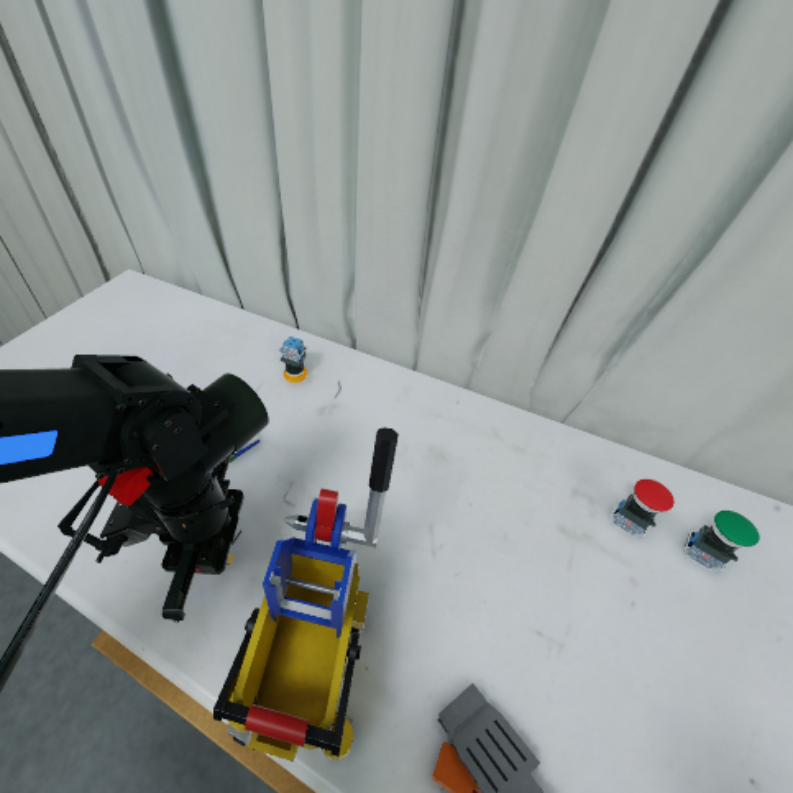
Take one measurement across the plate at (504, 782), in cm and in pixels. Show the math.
Real size ≈ 5.5 cm
Edges: (477, 786), (527, 747)
Size in the image = √((527 - 477)² + (786 - 747)²) = 63 px
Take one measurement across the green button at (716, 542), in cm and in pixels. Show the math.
Real size ≈ 8.1 cm
Edges: (693, 561), (748, 519)
Size in the image = √((748 - 693)² + (561 - 519)²) = 69 px
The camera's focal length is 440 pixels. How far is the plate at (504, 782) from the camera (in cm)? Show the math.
Depth = focal length × real size / size in the image = 440 × 5.5 / 63 = 38.4 cm
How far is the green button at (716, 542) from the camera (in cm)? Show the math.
Depth = focal length × real size / size in the image = 440 × 8.1 / 69 = 51.7 cm
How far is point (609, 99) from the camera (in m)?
0.429
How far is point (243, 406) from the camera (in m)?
0.379
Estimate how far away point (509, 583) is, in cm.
51.1
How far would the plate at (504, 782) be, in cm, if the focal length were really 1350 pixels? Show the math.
Depth = focal length × real size / size in the image = 1350 × 5.5 / 63 = 117.9 cm
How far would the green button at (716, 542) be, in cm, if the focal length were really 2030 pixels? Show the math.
Depth = focal length × real size / size in the image = 2030 × 8.1 / 69 = 238.3 cm
